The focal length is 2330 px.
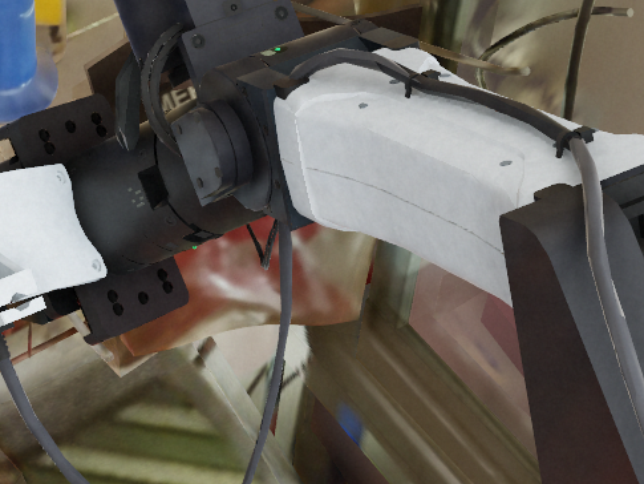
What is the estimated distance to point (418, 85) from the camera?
809mm

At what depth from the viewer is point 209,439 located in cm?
137.3

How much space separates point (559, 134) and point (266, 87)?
154 mm

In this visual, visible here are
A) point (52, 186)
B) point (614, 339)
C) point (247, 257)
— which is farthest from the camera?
point (247, 257)

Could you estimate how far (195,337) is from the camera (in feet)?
4.068

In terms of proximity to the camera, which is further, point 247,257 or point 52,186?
point 247,257

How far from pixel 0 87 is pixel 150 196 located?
0.095 m

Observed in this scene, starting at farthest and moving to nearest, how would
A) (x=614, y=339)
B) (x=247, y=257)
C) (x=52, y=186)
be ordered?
(x=247, y=257) > (x=52, y=186) > (x=614, y=339)

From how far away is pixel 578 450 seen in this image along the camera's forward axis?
0.699 m

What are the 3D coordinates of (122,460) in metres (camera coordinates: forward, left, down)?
(1.356, 0.116, 0.128)

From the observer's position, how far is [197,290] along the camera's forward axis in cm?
121.0

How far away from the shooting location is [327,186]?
84.1 cm

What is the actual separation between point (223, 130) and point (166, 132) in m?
0.050

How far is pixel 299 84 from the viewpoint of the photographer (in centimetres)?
84.7

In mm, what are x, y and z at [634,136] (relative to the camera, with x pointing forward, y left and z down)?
(740, -99, -33)

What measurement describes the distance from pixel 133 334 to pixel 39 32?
0.701 ft

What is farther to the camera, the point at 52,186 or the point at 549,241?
the point at 52,186

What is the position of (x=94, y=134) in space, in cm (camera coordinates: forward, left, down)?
(102.7, 10.0, -4.7)

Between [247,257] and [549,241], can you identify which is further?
[247,257]

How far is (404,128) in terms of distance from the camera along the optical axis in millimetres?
794

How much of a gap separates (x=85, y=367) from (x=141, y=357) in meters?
0.145

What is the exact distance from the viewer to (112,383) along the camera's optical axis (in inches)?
54.64

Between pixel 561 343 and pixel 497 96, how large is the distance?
4.72 inches
